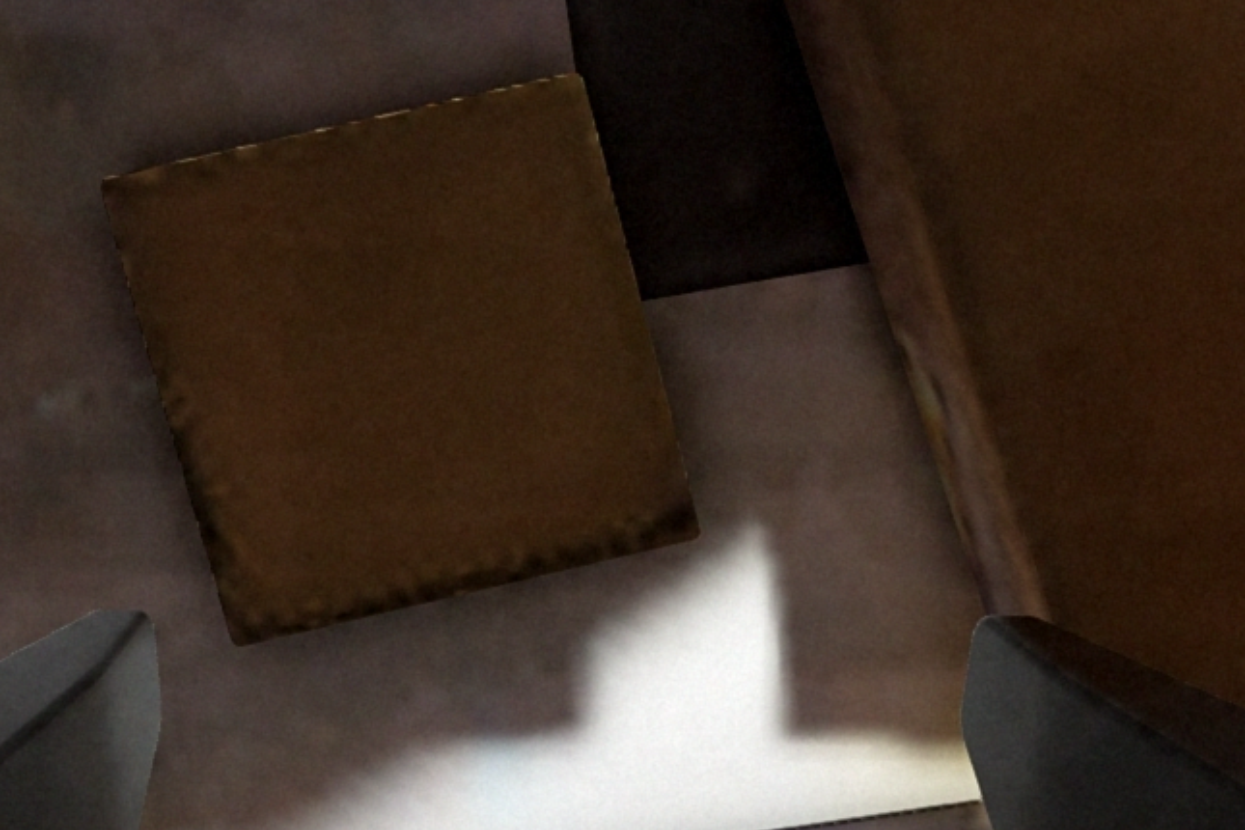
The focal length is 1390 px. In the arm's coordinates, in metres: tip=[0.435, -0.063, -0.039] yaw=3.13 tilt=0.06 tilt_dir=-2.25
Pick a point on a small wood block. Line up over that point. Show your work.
Small wood block: pixel (369, 450)
Where the gripper would land: (535, 556)
Error right in the picture ~ -0.016 m
Error up in the picture ~ 0.011 m
Picture right, in the arm's axes = (cos(yaw), sin(yaw)) = (cos(3.13), sin(3.13)) = (-1.000, 0.012)
Picture up, in the arm's axes = (-sin(yaw), cos(yaw)) = (-0.012, -1.000)
Move = error right * picture right + error up * picture up = -0.016 * (-1.000, 0.012) + 0.011 * (-0.012, -1.000) = (0.016, -0.011) m
New position = tip + move = (0.435, -0.063) + (0.016, -0.011) = (0.451, -0.074) m
Length of the move = sqrt(0.016**2 + (-0.011)**2) = 0.019 m
Lined up before the move (within 0.02 m)? 0.019 < 0.02, so yes
